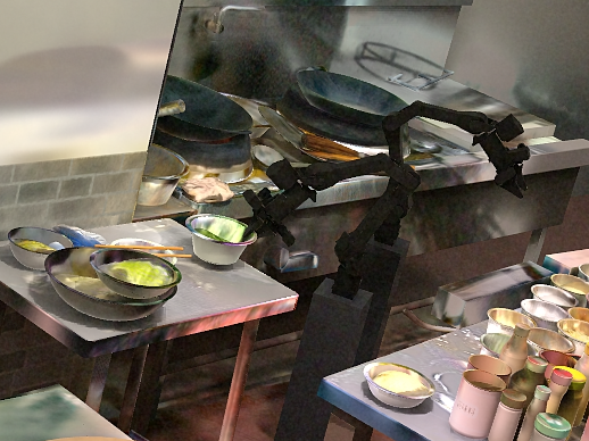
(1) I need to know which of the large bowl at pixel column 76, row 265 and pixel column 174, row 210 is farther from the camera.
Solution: Pixel column 174, row 210
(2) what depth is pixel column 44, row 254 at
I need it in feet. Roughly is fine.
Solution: 12 feet
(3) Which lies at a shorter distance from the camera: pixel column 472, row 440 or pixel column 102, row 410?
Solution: Pixel column 472, row 440
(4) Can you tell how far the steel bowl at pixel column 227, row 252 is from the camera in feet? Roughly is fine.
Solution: 13 feet
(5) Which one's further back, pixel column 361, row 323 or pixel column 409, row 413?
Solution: Pixel column 361, row 323
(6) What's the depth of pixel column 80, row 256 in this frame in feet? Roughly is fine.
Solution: 13 feet
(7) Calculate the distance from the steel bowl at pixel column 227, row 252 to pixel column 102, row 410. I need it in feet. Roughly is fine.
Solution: 4 feet
